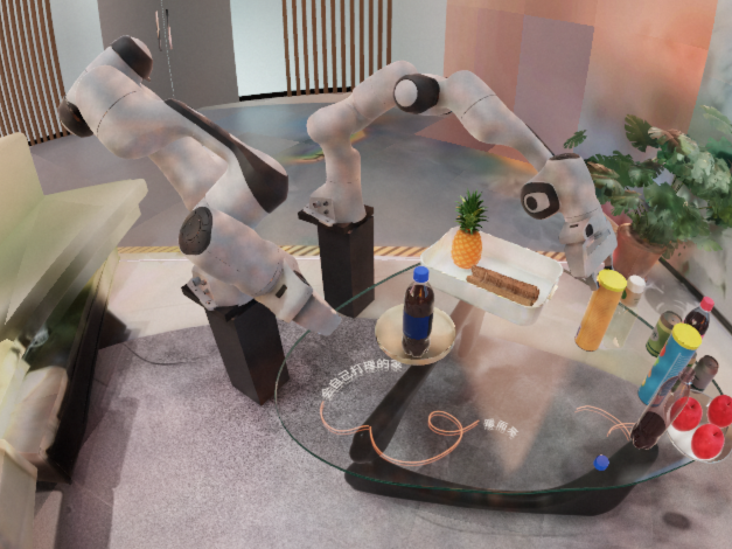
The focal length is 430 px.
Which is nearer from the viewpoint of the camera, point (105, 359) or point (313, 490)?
point (313, 490)

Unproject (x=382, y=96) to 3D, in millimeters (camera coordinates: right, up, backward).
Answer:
(40, 475, -1068)

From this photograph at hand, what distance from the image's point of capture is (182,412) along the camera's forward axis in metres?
1.242

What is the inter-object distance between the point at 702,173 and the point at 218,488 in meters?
1.803

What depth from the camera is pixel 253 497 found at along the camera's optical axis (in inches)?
40.32

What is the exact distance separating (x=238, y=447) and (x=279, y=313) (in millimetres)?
756

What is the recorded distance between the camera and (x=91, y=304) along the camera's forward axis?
146.1 centimetres

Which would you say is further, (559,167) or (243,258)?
(559,167)

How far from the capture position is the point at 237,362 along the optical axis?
1192 mm

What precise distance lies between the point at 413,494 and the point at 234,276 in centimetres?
75.5

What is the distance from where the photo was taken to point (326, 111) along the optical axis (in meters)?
1.155

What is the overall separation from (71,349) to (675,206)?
2.165 meters

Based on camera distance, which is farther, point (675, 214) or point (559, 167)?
point (675, 214)

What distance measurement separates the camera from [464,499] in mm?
949

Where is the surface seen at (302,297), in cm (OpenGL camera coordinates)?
(-8.9, -3.2, -59.9)

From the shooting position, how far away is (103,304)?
5.342 ft

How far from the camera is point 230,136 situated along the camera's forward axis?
609 millimetres
